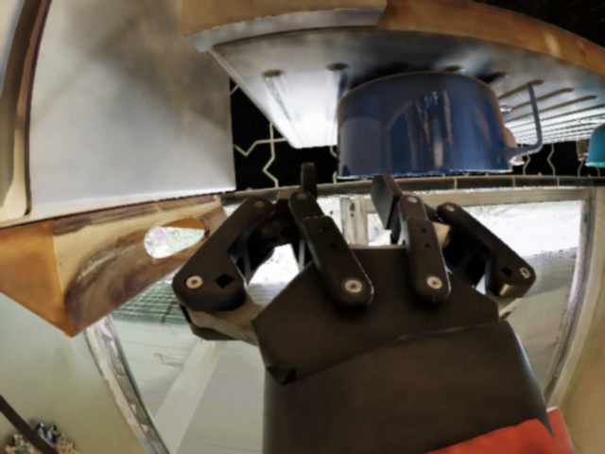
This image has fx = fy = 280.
Q: What's the as-the-crow-flies distance from the point at column 138, row 251 to the wooden tray @ column 44, row 272?
A: about 8.9 cm
Q: Checking: how far is the blue round container @ column 393, row 116 from my camera right now?
A: about 11.1 cm
Q: How far do you reckon the point at column 136, row 171 is from the blue round container @ column 393, row 116?
A: about 16.3 cm
Q: Which is closest to the camera between the point at column 138, row 251 and the point at column 359, row 83?
A: the point at column 359, row 83
